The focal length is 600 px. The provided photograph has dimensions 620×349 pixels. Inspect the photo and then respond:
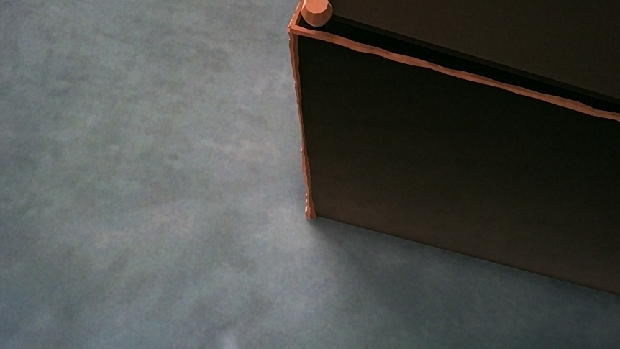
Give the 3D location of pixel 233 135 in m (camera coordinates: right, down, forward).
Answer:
(-0.021, -0.011, 0.166)

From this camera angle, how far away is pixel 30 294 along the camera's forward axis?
0.153 meters

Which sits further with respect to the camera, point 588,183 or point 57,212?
point 57,212

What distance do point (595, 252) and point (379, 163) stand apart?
0.046 metres

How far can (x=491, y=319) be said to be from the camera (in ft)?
0.482

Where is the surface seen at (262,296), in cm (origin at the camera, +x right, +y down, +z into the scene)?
(-1.2, 3.1, 15.1)

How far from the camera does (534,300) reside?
5.83 inches

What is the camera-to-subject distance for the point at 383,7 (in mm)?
75

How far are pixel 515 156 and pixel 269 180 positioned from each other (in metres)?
0.082

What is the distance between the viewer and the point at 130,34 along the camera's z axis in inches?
7.04

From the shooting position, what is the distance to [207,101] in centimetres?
17.0

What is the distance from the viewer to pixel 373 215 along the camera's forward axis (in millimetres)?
140

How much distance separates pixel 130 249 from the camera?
0.156 metres

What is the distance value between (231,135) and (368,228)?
0.046 metres

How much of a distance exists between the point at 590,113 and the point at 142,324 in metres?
0.116

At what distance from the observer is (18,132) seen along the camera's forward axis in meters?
0.169

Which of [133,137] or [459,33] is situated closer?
[459,33]

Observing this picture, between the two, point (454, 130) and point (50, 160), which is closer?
point (454, 130)

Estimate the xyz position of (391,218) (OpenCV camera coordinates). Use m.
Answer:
(0.019, 0.010, 0.137)

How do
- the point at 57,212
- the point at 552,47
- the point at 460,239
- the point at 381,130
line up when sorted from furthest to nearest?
the point at 57,212
the point at 460,239
the point at 381,130
the point at 552,47

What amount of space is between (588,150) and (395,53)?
0.098ft

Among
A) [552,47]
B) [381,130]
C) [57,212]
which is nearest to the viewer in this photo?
[552,47]

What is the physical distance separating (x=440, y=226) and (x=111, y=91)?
10.1cm
